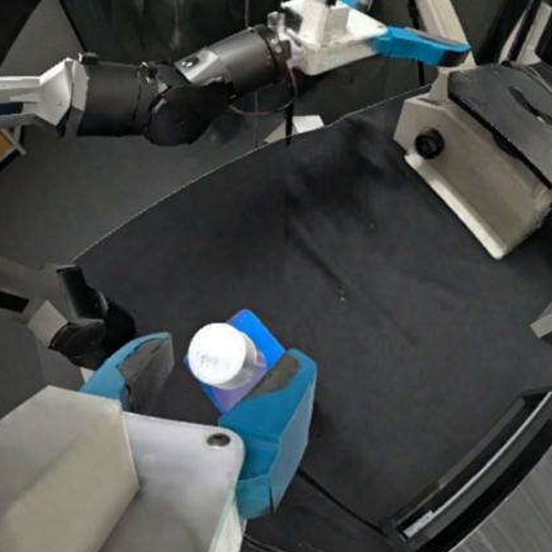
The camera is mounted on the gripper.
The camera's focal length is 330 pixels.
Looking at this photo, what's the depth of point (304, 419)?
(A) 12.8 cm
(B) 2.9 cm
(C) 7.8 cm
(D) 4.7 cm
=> (A)
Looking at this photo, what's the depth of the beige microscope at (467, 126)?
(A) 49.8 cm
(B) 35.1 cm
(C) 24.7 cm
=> (B)
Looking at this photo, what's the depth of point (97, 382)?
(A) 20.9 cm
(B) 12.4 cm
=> (B)
